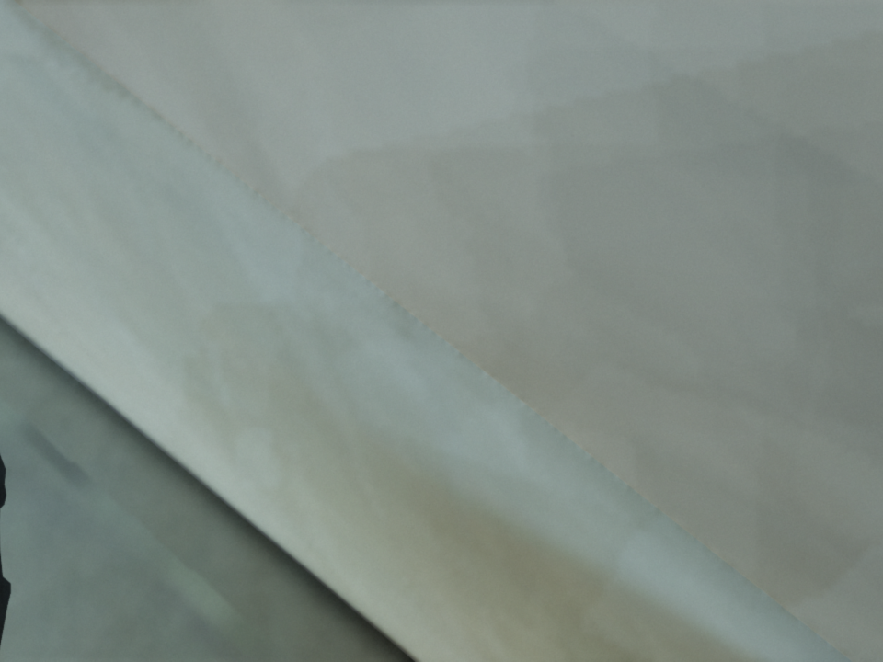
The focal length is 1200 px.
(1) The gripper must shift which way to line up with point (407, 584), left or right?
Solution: left
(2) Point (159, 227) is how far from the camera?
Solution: about 8 inches
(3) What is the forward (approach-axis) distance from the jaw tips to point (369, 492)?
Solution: about 3 inches
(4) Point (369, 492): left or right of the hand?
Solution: left
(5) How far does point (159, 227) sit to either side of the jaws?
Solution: 2 inches left
